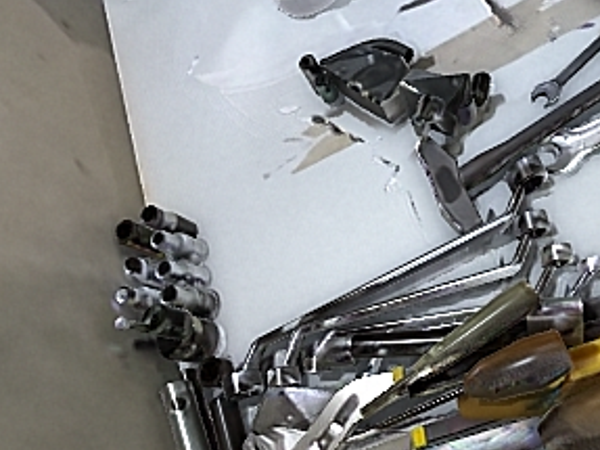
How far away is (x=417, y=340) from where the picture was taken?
0.224m

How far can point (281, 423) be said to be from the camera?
26.0 cm

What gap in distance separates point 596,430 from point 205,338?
0.907ft

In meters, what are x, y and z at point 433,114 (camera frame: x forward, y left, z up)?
(0.265, -0.091, 0.067)

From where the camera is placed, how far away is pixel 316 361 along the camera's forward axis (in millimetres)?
257

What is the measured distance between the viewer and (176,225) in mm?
374

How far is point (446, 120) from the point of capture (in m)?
0.278

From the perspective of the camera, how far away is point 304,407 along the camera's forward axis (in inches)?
10.11

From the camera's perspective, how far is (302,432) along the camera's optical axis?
23.9cm

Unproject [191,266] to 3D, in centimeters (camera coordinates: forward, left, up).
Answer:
(35.4, 8.0, -4.4)

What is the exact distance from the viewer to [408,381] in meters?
0.202

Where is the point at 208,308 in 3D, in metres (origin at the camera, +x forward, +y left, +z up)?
(0.340, 0.068, -0.076)

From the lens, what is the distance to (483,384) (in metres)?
0.172
